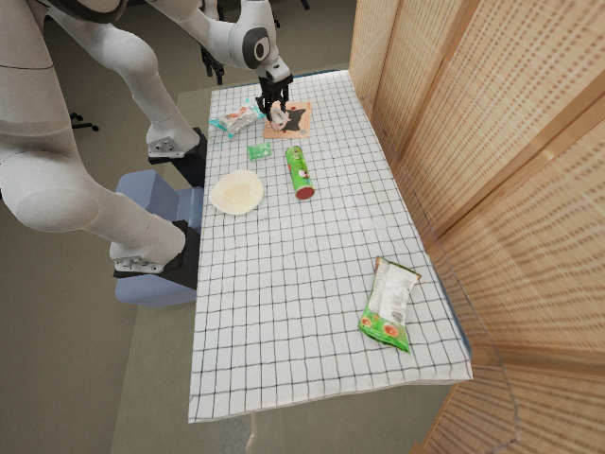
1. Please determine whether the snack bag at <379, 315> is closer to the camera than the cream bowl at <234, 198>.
yes
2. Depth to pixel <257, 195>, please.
76.9 cm
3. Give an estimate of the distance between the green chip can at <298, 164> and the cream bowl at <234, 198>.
26.5 cm
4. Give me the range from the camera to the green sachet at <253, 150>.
88.4 cm
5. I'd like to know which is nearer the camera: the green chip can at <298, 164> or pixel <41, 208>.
pixel <41, 208>
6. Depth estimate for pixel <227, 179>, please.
81.1 cm
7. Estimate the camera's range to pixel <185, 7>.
39.2 cm
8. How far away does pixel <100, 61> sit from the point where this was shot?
63.3 cm
